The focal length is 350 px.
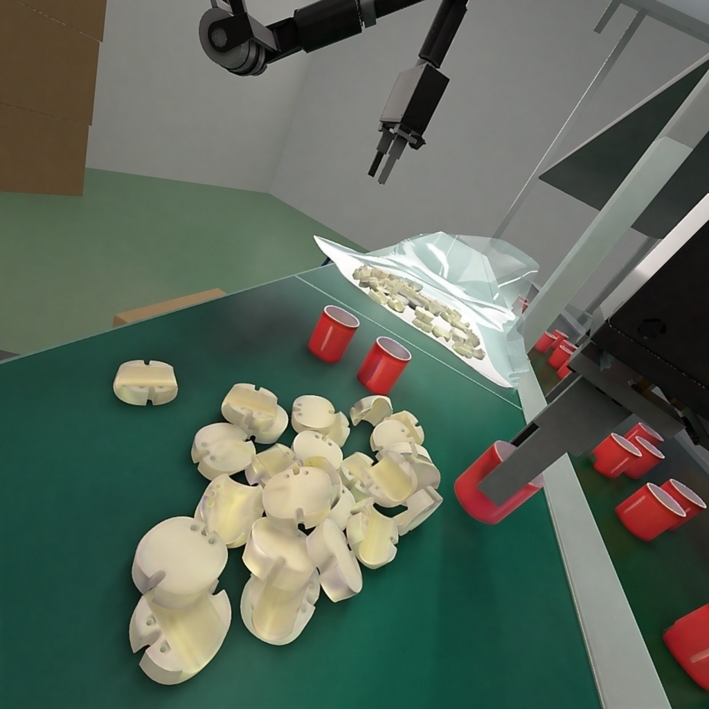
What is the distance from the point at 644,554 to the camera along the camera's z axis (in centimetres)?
27.2

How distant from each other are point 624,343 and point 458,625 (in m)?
0.14

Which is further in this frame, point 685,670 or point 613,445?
point 613,445

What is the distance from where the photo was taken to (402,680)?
0.12 m

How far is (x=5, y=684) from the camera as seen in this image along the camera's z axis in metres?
0.09

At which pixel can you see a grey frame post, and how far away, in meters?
(608, 218), 0.489 meters

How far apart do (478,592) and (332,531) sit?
0.09 meters

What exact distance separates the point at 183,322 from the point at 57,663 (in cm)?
18.1

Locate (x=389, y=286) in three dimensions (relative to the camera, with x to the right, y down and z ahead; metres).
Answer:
(0.050, -0.096, 0.498)

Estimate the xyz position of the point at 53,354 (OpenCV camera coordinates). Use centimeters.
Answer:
(-14.5, 0.0, 17.0)

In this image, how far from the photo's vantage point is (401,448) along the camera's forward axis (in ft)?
0.64

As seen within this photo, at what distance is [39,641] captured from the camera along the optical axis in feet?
0.31

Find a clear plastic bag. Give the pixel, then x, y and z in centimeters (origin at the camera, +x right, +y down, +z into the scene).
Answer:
[505,275], at (32.2, -16.8, 75.2)

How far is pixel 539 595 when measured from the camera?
18.3 centimetres

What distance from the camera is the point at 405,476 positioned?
17.4 centimetres

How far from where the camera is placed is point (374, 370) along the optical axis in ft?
0.88

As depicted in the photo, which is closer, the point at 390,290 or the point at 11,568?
the point at 11,568

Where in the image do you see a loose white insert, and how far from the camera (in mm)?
(161,561), 111 mm

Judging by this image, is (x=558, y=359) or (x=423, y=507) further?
(x=558, y=359)

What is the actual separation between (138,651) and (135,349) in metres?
0.14

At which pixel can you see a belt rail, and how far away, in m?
(600, 602), 0.195 m

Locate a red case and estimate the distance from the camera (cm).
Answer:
(635, 514), 28.8 cm
